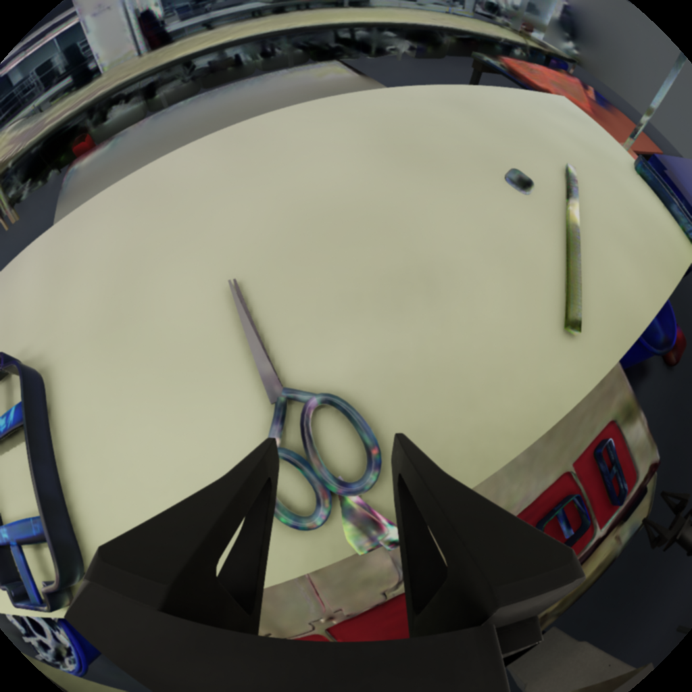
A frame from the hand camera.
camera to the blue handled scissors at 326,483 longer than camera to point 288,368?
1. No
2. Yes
1. No
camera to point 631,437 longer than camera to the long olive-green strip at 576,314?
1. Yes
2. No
1. Yes
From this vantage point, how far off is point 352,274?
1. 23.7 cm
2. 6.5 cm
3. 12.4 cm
1. 23.7 cm
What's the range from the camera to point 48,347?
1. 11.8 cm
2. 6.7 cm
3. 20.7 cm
3. 20.7 cm
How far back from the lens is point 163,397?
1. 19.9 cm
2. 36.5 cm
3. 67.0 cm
1. 19.9 cm
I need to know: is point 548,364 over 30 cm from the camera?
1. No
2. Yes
1. No
